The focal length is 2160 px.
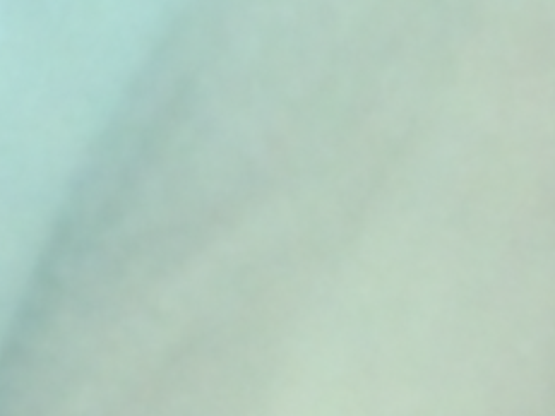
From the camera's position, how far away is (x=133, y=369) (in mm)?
217

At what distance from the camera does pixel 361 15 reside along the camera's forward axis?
0.210 meters

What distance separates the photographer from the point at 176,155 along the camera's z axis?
8.24 inches

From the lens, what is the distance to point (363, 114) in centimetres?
21.2

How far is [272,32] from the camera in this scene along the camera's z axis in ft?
0.682

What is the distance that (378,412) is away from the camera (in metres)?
0.213

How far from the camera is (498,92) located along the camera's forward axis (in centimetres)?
21.0

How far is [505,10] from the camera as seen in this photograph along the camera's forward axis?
0.209 metres
